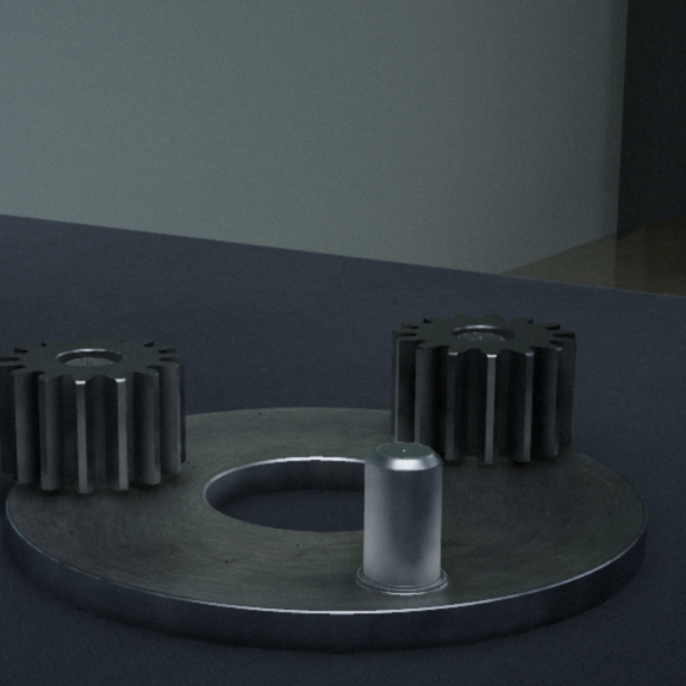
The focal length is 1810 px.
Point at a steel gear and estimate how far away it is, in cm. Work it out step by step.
Location: (461, 405)
Opposite edges: (391, 385), (573, 391)
Span in the image = sqrt((573 - 391)^2 + (391 - 385)^2) = 182 px
Real span: about 4.2 cm
Depth = focal length * real span / span in the image = 1810 * 4.2 / 182 = 41.8 cm
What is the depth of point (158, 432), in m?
0.396
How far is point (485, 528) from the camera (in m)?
0.371
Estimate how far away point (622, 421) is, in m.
0.473
